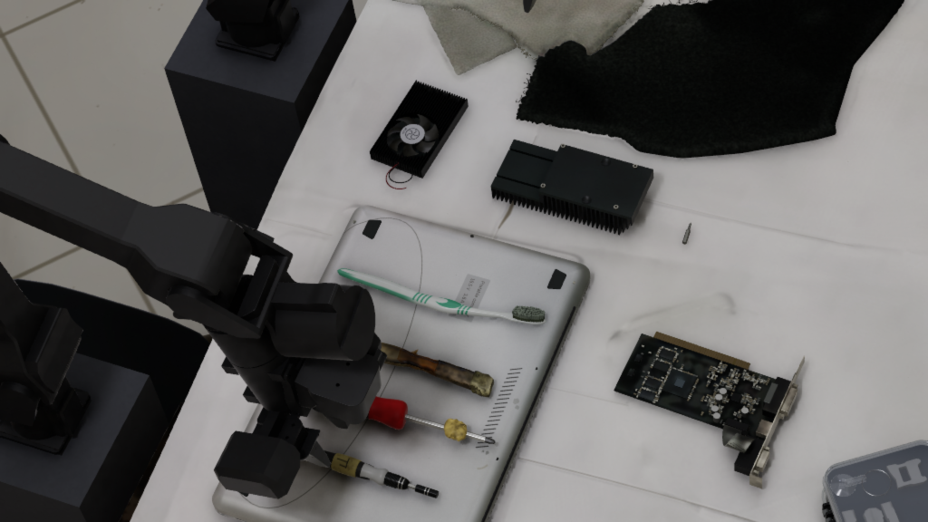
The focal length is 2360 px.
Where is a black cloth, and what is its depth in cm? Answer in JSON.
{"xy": [694, 109], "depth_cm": 219.9}
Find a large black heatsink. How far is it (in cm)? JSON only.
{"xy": [607, 198], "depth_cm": 212.2}
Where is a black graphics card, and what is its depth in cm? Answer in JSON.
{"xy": [719, 389], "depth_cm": 203.5}
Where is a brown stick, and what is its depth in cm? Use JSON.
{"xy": [443, 368], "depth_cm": 204.5}
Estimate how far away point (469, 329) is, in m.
2.078
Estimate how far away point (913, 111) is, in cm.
218.5
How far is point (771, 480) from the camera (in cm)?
198.8
